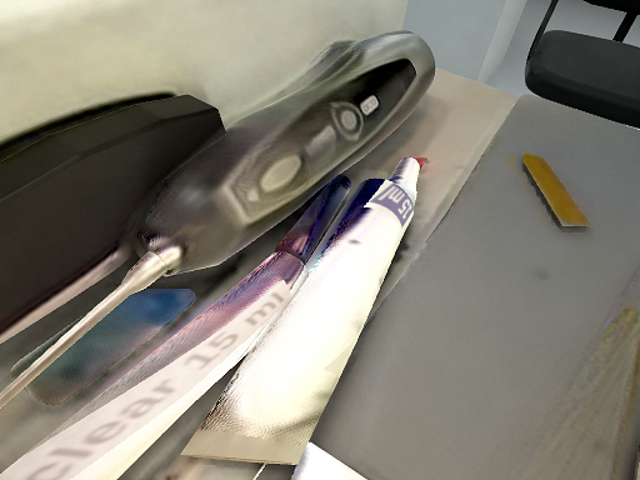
Can you measure the white glue tube at x=358, y=263 to the yellow strip at x=571, y=210? [centimeters] Return JSON.
Answer:
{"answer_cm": 8.5}
How far into the scene is the white glue tube at x=358, y=263, counting from the camera? [centimeters] Return JSON.
Answer:
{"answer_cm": 10.9}
How far into the scene is the surface at x=494, y=175, counting from the camera? [centimeters] Return JSON.
Answer:
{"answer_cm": 15.9}
Who is nearer to the camera, the yellow strip at x=571, y=210 or the surface at x=244, y=366? Return JSON.
Answer:
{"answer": "surface at x=244, y=366"}
